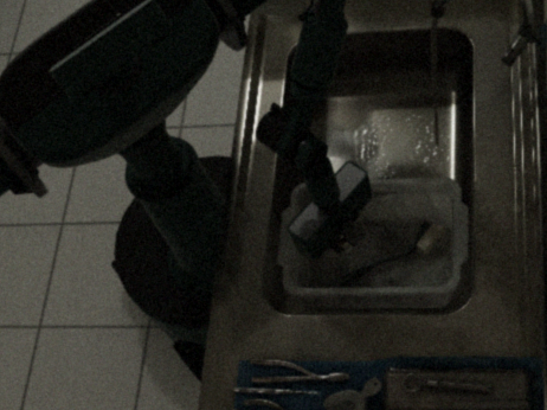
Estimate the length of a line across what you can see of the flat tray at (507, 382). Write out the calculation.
Actual size ≈ 21.0 cm
Opposite edges: (383, 389), (529, 389)
Size in pixels = 529 - 383 = 146 px
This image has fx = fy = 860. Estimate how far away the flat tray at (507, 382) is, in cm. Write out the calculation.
Depth = focal length * actual size / size in pixels = 860 * 21.0 / 146 = 123.7 cm
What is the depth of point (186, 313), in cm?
210.4
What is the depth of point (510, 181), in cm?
140.8
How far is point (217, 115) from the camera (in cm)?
269.0
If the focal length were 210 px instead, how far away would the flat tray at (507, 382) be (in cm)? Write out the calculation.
Depth = focal length * actual size / size in pixels = 210 * 21.0 / 146 = 30.2 cm
